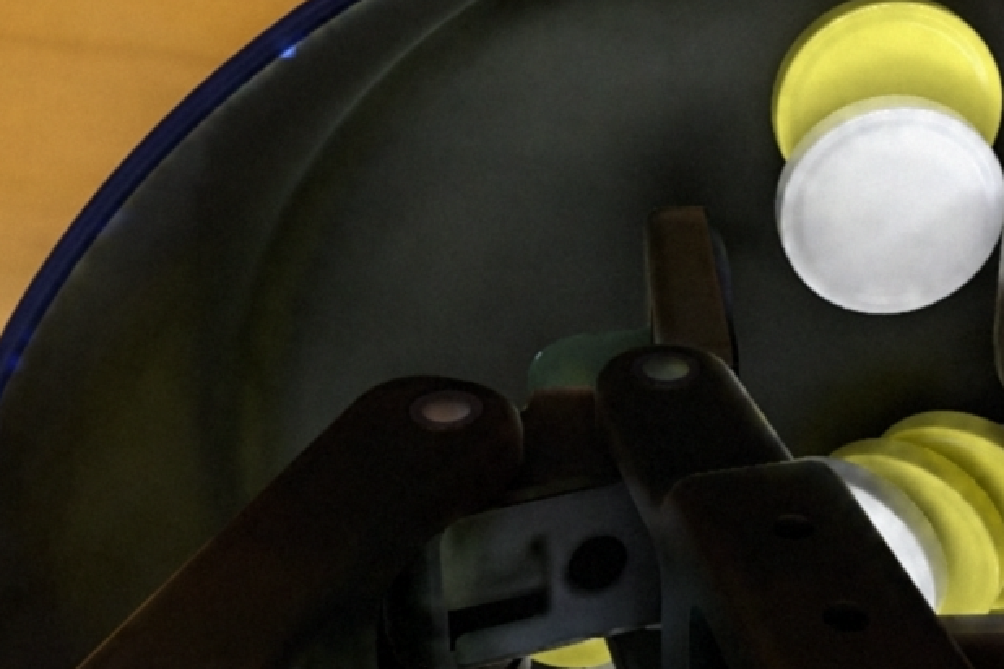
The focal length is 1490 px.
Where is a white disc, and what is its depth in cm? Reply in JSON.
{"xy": [915, 177], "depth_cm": 17.2}
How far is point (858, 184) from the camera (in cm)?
17.1
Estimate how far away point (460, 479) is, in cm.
11.2
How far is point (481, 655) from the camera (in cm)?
12.0
